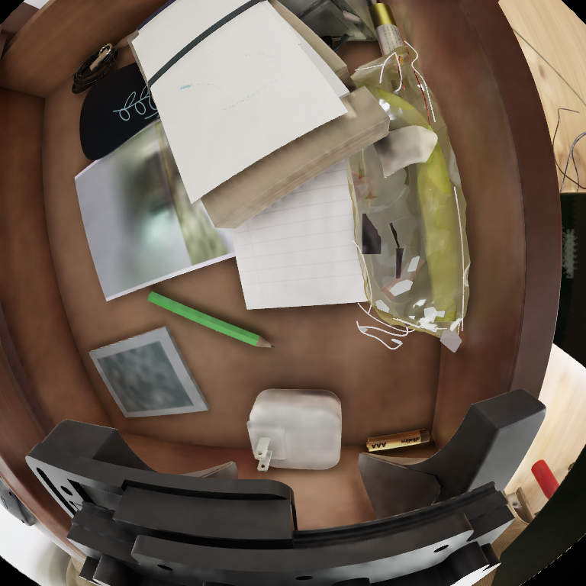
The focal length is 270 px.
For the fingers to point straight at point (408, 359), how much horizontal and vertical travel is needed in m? Shift 0.072 m right and 0.052 m up.
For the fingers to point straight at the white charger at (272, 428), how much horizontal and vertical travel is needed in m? Shift 0.014 m left and 0.012 m up.
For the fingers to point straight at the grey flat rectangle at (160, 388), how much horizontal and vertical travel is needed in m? Shift 0.103 m left and 0.014 m up.
